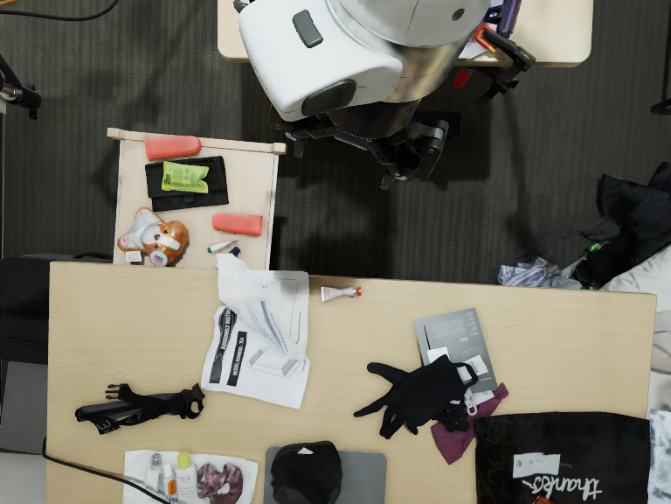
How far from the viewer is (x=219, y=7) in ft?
2.399

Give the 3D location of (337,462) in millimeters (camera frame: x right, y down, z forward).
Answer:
(4, 408, 778)

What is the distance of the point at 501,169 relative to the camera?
1.541 m

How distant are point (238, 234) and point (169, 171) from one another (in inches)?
7.62

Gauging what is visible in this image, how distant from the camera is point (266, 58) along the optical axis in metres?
0.211

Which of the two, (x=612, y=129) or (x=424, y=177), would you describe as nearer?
(x=424, y=177)

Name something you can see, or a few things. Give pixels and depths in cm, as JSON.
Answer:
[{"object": "green packet", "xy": [188, 181], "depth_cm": 84.0}, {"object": "orange plush puppy", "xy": [175, 240], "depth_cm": 82.9}, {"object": "black gloves", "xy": [410, 405], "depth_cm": 76.0}, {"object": "grey cardboard packaging", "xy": [466, 340], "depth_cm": 78.8}, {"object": "black pouch", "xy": [217, 192], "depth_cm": 86.8}]

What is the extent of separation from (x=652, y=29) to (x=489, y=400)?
1603mm

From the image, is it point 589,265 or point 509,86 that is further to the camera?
point 589,265

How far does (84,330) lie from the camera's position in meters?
0.819

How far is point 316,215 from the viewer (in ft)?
5.121

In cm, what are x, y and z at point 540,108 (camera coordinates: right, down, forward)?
(78.2, -54.9, 152.8)

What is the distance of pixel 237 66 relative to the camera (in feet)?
5.047

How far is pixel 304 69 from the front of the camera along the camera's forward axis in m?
0.207

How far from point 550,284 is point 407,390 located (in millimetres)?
913

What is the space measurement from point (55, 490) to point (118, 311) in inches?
15.83

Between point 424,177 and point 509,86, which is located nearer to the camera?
point 424,177

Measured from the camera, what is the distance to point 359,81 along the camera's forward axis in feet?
0.701
